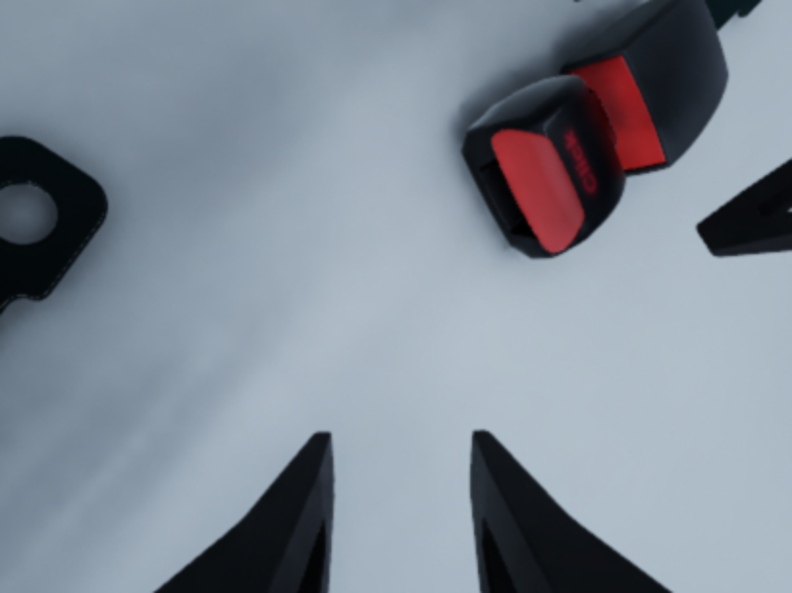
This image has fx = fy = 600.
Query: Does the black buckle extender @ (509, 153) lie left or right of the jaws? Answer in JSON.
Result: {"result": "right"}
Query: Using the camera on the wrist, should the hand be nudged up or down to point right at the black seat belt buckle @ (648, 66)? Answer in JSON.
Result: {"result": "up"}
Query: How far forward until the jaws are level with the black buckle extender @ (509, 153)? (Unit: inches) Answer in JSON.
Result: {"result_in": 3.8}
